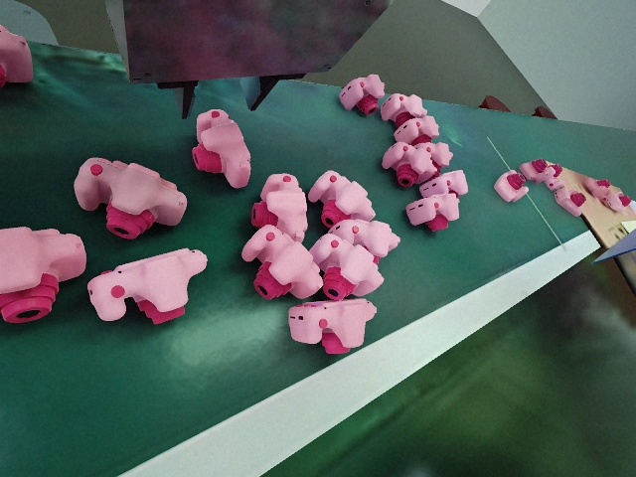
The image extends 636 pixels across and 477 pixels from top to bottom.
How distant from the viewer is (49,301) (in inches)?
8.38

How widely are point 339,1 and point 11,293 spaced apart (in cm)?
25.9

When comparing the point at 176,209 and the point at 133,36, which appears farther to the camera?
the point at 176,209

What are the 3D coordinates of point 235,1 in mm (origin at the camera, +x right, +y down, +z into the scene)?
(-41, -117, 163)

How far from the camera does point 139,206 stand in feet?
0.814

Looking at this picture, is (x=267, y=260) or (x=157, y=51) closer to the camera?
(x=157, y=51)

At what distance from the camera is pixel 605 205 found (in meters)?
0.989

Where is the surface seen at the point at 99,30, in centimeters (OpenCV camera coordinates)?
(-90.4, -86.3, 136.5)

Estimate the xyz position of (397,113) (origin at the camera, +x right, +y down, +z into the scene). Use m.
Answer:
(0.142, -0.221, 0.584)

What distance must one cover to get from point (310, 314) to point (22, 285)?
0.192m

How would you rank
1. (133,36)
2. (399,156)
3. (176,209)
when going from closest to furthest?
(133,36) < (176,209) < (399,156)

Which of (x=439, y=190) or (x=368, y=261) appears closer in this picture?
(x=368, y=261)

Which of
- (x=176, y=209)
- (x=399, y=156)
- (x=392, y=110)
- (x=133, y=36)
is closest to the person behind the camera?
(x=133, y=36)

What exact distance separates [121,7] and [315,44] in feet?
0.391

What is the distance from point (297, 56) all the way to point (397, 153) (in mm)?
288

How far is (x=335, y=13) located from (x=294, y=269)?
186 mm

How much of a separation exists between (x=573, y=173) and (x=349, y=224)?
3.231 ft

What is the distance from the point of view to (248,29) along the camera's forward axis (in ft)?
0.615

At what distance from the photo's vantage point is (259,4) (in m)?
0.170

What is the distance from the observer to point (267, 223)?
12.91 inches

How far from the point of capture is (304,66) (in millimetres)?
252

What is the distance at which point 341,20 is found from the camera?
0.207 m

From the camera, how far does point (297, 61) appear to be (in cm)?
24.1
